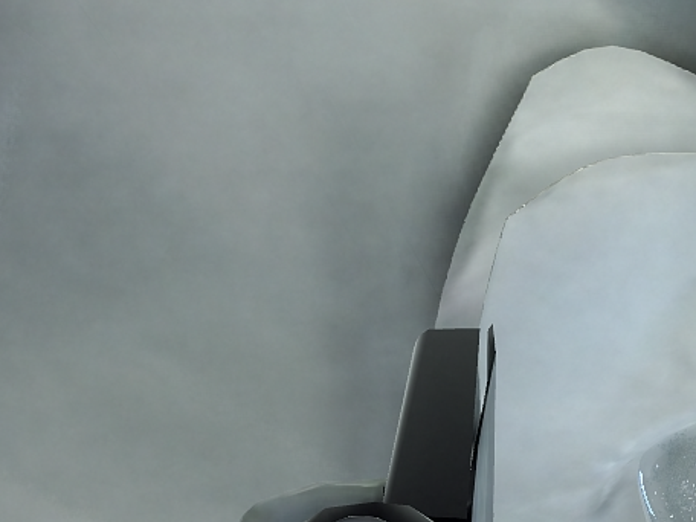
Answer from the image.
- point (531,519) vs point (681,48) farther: point (531,519)
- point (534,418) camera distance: 366 millimeters
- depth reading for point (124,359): 378 millimeters
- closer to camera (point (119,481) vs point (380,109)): point (380,109)
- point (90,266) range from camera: 357 millimeters
